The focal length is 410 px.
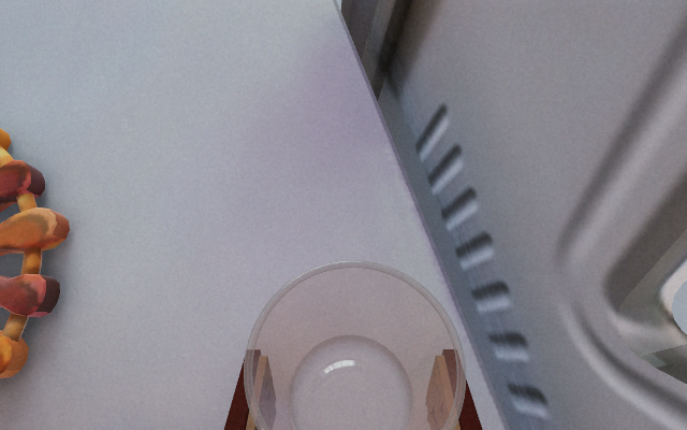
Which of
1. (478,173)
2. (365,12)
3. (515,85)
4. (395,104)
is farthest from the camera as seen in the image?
(365,12)

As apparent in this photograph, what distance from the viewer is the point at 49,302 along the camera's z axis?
0.509 ft

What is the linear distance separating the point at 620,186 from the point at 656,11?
0.041 metres

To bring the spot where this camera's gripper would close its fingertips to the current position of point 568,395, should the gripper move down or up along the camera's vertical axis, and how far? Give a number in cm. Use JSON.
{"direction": "down", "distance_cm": 1.8}

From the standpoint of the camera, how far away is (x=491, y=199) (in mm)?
167

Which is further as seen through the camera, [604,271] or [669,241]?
[604,271]

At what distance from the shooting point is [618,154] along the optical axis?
10.6 centimetres

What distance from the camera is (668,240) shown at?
0.097 metres

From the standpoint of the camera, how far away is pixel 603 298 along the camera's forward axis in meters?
0.119

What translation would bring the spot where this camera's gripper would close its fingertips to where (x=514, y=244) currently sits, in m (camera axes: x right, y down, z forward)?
(0.064, -0.033, 0.045)

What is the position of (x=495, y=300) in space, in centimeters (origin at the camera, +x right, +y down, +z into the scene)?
(6.7, 3.8, 17.9)

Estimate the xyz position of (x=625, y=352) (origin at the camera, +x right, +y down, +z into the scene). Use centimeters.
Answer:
(8.0, 3.9, 11.5)

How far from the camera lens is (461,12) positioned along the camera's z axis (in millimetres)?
162

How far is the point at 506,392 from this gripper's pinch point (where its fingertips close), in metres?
0.109

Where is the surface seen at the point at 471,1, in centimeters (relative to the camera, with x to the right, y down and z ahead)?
(4.9, -8.1, 15.4)

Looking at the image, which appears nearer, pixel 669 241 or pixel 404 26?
pixel 669 241

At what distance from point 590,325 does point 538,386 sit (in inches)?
1.84

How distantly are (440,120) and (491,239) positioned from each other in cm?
6.3

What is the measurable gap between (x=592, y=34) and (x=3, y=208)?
0.221m

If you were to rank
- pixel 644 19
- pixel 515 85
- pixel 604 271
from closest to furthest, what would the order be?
pixel 644 19 < pixel 604 271 < pixel 515 85

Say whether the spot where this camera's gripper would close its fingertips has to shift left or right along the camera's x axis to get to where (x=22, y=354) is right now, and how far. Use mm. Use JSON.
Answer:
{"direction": "left", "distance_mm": 122}

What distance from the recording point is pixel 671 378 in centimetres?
10.3

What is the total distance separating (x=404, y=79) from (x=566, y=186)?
128 mm

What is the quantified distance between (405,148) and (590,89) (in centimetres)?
14.2

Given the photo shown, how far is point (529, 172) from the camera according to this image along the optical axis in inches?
5.54

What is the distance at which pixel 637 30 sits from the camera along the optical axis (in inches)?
3.75

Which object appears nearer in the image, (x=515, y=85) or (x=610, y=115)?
(x=610, y=115)
